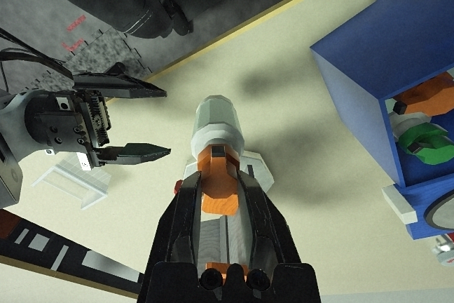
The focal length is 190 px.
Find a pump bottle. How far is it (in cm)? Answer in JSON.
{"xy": [220, 165], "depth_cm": 10.3}
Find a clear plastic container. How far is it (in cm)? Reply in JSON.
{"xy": [72, 172], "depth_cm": 30.2}
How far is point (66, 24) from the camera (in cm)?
88.2
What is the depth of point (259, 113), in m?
0.264
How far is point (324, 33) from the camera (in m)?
0.198
